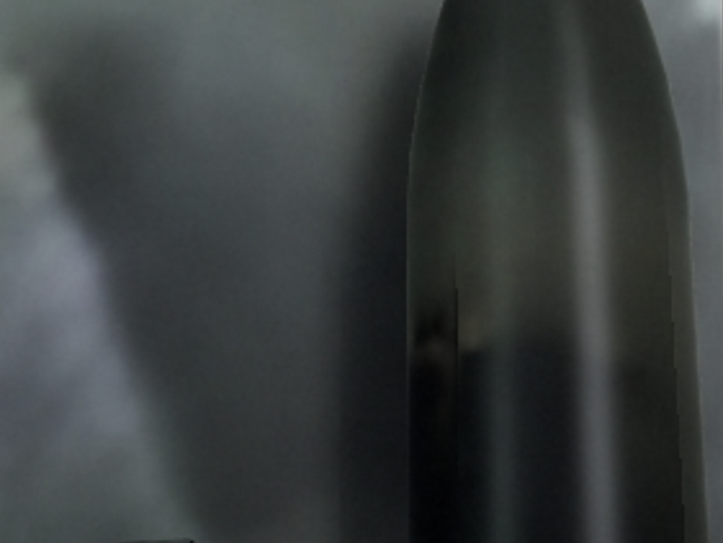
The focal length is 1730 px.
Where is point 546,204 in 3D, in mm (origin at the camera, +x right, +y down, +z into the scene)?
(23, -8, 217)

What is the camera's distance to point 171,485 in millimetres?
245

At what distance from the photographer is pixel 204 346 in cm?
25.0

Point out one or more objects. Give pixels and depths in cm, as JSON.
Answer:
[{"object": "black cylinder", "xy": [513, 263], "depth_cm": 21.6}]

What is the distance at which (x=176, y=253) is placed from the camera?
0.253m

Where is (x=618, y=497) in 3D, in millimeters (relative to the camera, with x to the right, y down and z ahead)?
(31, 27, 208)

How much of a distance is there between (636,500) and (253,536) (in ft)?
0.197

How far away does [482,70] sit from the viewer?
0.226m

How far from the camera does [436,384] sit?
0.720ft

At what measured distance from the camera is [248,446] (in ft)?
0.809

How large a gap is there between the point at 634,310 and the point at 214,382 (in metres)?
0.065

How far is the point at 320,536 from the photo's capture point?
244 millimetres

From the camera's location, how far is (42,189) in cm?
25.5
